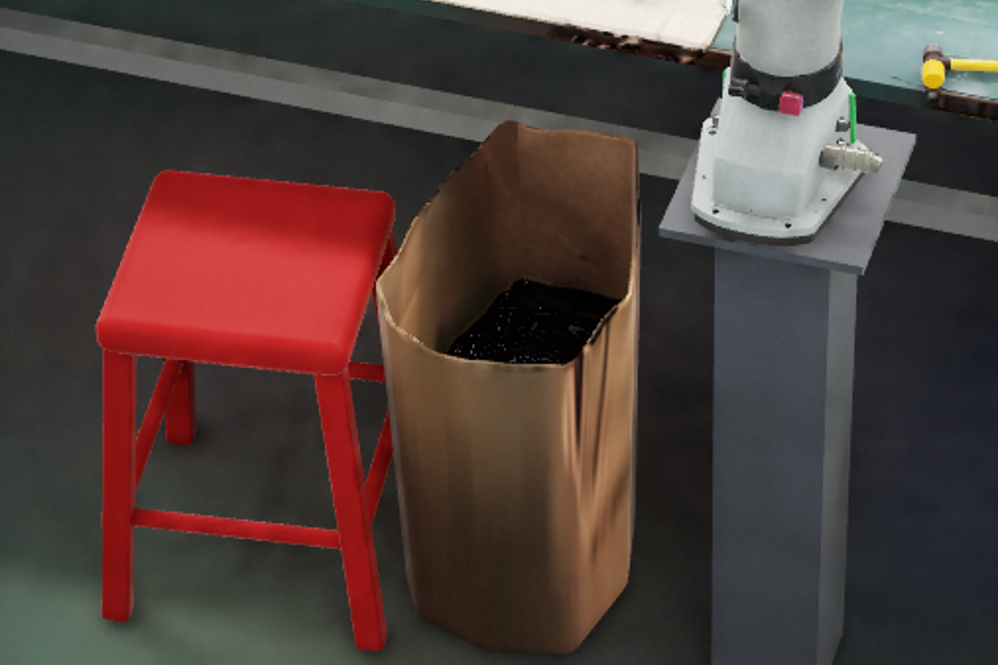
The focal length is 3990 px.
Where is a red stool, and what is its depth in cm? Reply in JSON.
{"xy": [239, 290], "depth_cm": 465.5}
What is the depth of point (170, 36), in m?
5.782
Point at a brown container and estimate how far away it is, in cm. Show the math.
Pixel: (508, 333)
Edges: (500, 652), (511, 120)
Apparent span = sqrt((511 - 500)^2 + (652 - 120)^2) = 532 px
Actual span: about 64.7 cm
Depth = focal length * actual span / apparent span = 3990 * 64.7 / 532 = 485.2 cm
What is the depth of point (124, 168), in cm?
555.9
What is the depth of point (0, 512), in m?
5.049
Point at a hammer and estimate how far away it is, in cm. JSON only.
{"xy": [932, 81], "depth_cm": 445.3}
